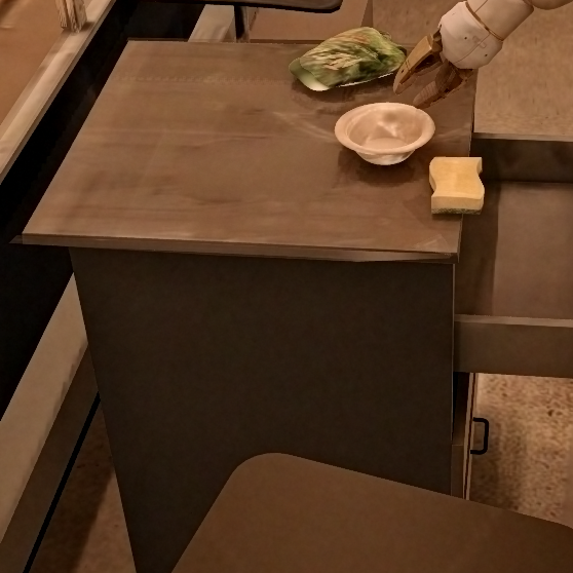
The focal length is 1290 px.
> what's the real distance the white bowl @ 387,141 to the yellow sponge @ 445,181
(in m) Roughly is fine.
0.2 m
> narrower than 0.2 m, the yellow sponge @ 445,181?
yes
